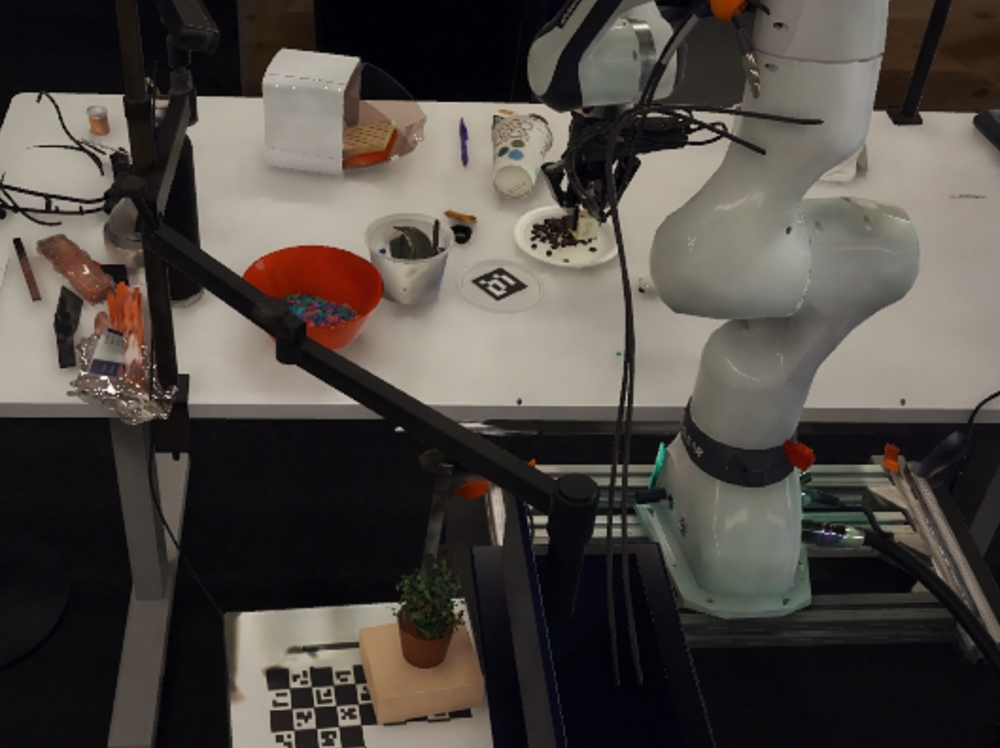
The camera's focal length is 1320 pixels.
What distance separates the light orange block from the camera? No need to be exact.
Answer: Roughly 1.2 m
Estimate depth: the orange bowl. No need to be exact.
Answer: Roughly 1.7 m
